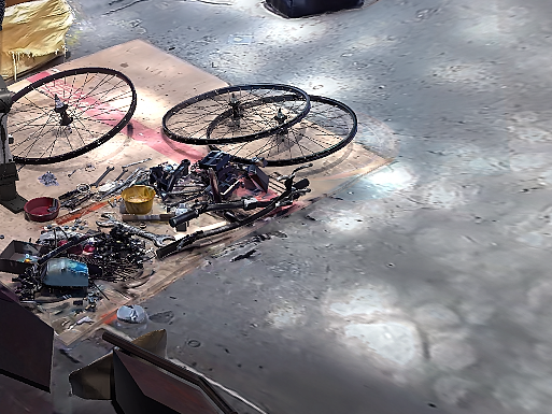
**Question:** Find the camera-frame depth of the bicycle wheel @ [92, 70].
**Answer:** 5.09 meters

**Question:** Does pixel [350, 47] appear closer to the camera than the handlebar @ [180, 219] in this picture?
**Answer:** Nope

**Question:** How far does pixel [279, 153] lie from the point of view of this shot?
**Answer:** 4.84 meters

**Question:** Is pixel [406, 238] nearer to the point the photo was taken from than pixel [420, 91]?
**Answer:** Yep

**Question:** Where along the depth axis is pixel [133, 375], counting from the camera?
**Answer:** 3.40 meters

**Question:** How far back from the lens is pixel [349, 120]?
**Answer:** 5.09 meters

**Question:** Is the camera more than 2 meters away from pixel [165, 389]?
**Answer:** Yep

